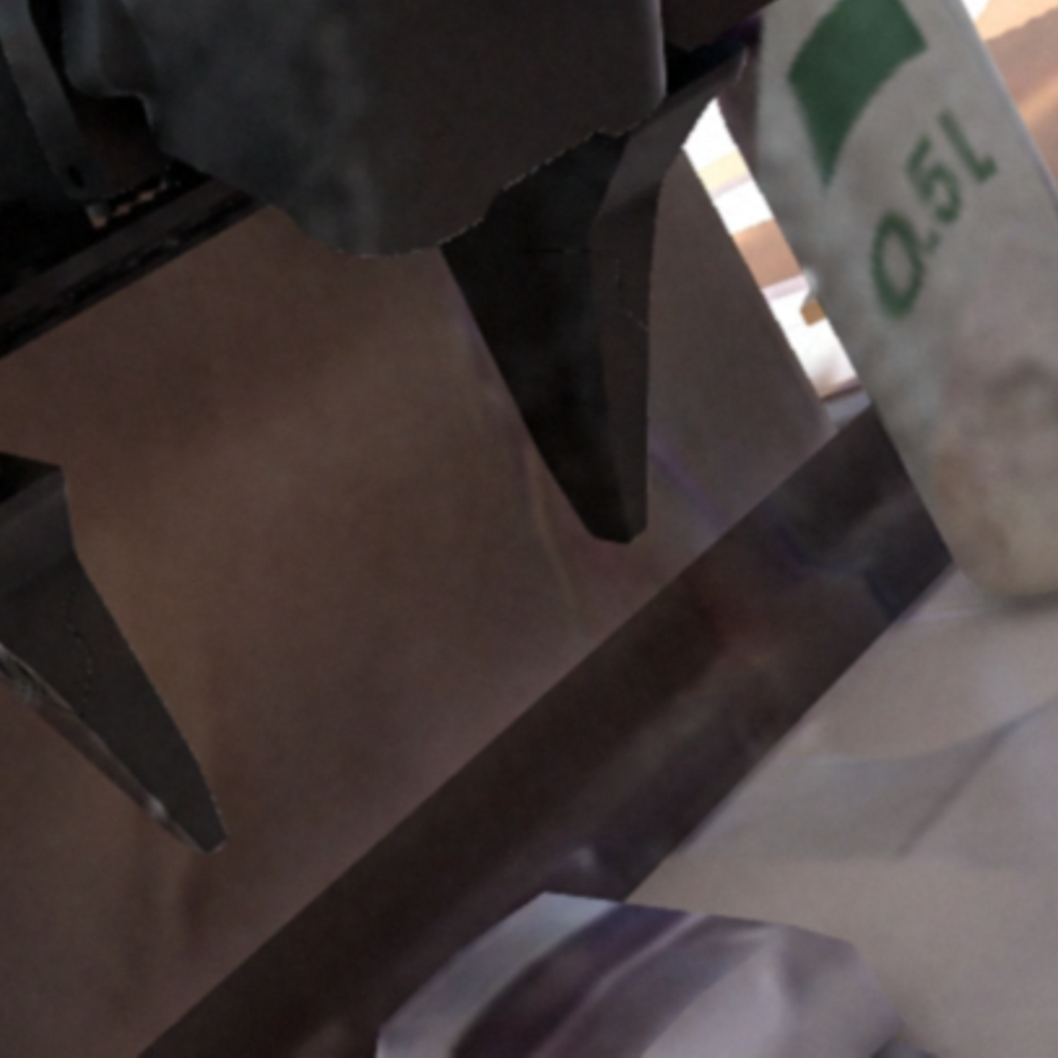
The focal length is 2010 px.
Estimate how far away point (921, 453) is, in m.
0.490
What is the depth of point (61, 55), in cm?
23.2
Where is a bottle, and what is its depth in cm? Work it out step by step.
Location: (895, 87)
Edge pixels: (795, 257), (1031, 136)
Size in pixels = √((1031 − 795)² + (257 − 136)²) = 265 px
True size ≈ 6.0 cm
Distance = focal length × true size ÷ size in pixels = 2010 × 6.0 ÷ 265 = 45.5 cm
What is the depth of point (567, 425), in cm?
31.9
